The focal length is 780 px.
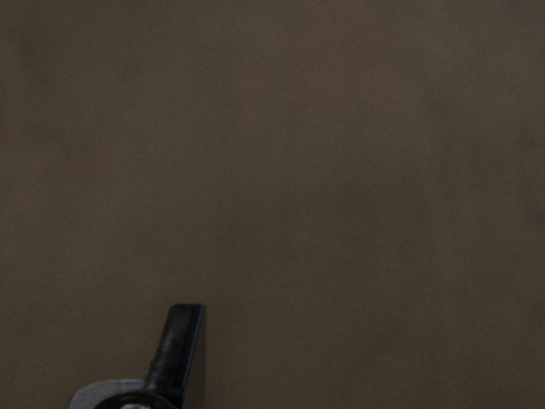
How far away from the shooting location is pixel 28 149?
24.2cm

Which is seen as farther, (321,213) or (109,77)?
(109,77)

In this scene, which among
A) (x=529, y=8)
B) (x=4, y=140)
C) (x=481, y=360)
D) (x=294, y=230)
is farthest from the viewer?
(x=529, y=8)

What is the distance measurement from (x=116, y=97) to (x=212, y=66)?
0.035m

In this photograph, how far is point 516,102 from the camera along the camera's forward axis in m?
0.254

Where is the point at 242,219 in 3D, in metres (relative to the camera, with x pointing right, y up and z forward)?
(-0.009, -0.004, 0.223)

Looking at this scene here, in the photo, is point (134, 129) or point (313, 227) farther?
point (134, 129)

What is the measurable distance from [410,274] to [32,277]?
0.102 m

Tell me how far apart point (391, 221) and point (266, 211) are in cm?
3.6

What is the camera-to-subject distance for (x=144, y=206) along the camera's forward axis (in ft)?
0.744

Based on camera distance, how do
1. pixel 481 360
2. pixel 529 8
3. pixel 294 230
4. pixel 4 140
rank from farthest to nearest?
pixel 529 8 → pixel 4 140 → pixel 294 230 → pixel 481 360

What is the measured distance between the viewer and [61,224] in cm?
22.3

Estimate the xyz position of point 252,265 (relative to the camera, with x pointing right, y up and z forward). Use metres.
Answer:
(-0.005, -0.017, 0.213)

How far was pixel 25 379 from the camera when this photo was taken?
7.55 inches

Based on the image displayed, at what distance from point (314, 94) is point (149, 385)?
0.154m

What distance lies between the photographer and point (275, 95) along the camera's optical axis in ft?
0.843

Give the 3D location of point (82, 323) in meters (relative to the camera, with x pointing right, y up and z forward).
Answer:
(-0.049, -0.031, 0.202)

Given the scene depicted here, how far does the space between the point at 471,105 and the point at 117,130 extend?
115mm

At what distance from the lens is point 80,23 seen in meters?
0.282

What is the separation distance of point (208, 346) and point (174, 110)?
88 millimetres

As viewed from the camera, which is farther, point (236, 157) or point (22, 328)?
point (236, 157)

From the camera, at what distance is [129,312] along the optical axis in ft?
0.668

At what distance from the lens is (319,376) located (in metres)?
0.191
